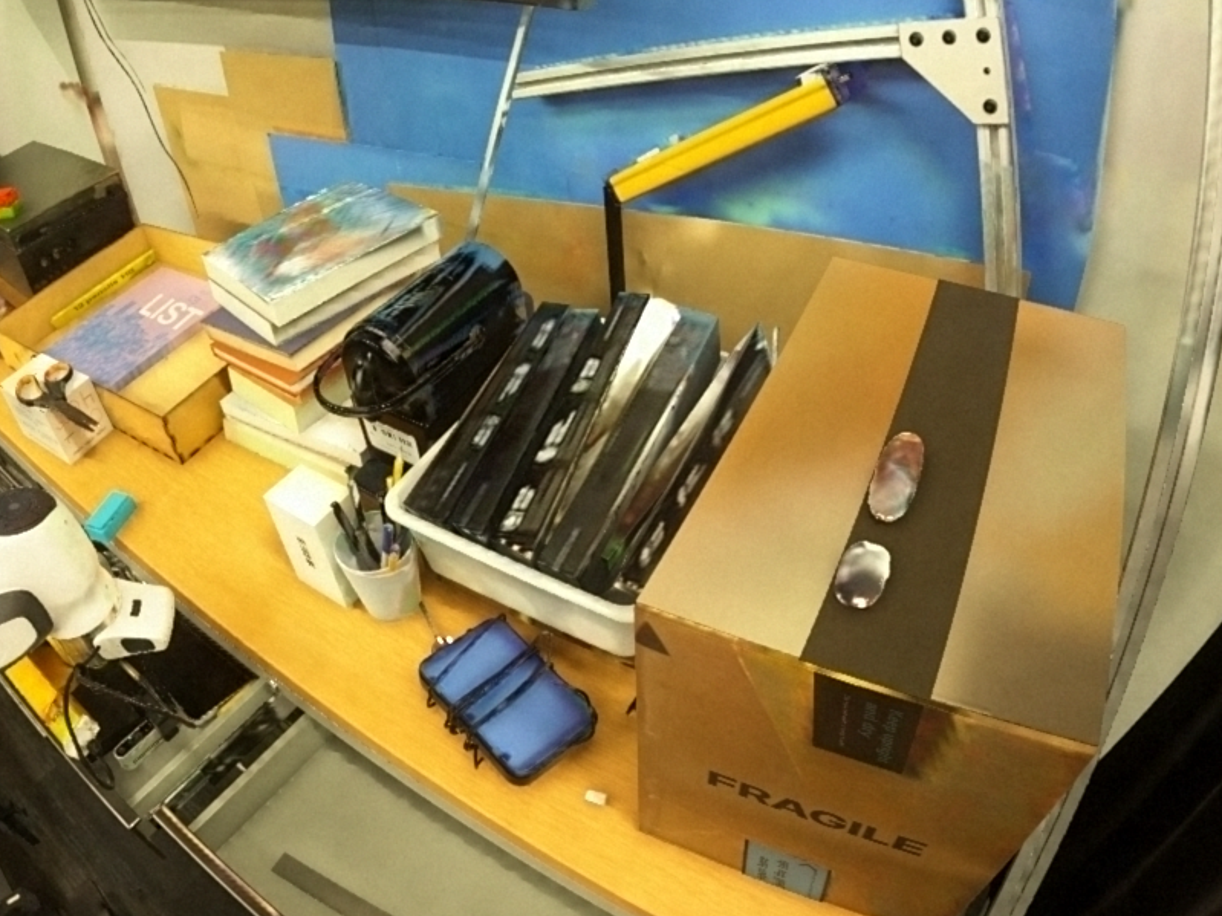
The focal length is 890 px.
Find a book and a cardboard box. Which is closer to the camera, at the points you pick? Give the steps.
Book: at (334, 217), depth ≈ 102.2 cm
Cardboard box: at (918, 684), depth ≈ 38.8 cm
Depths: 38.8 < 102.2
Closer: cardboard box
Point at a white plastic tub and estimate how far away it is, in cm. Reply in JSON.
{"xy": [507, 587], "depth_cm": 74.3}
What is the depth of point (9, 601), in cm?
63.7
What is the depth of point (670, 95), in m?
1.16
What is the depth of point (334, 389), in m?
1.01
